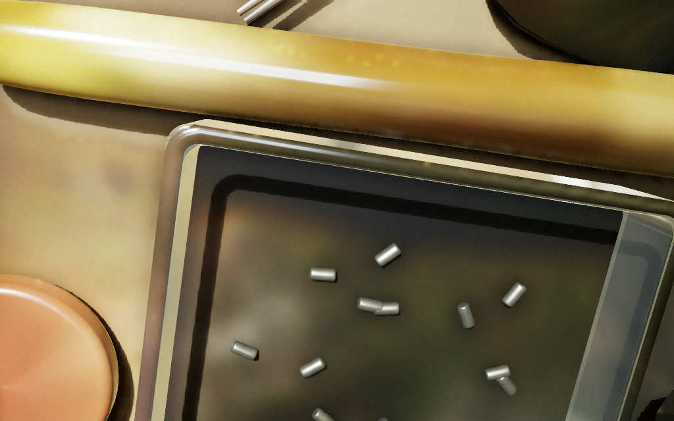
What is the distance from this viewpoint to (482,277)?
0.108m

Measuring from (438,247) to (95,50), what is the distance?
58mm

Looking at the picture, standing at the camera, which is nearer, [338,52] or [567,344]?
[338,52]

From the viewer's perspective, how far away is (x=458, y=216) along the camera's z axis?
0.105 metres

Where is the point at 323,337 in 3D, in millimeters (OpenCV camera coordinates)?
(-2, 20, 109)

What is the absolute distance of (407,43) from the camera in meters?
0.101

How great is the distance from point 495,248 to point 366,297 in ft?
0.072

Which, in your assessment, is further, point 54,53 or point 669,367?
point 669,367

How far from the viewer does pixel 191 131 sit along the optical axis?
86 millimetres

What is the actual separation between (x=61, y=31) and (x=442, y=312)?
0.070 meters

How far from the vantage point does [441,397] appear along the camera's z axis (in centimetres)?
11.3

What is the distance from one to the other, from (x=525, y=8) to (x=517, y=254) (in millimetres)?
38

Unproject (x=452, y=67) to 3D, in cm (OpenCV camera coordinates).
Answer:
(1.6, -1.9, 9.1)

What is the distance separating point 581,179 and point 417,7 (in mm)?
38

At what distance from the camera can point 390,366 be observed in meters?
0.111

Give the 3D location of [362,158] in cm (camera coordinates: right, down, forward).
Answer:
(0.3, -0.7, 8.9)

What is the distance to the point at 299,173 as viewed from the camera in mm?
102

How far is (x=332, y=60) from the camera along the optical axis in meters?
0.090

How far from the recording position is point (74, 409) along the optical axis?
104 millimetres

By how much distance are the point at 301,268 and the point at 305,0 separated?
0.040 meters

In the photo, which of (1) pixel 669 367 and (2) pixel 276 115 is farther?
(1) pixel 669 367
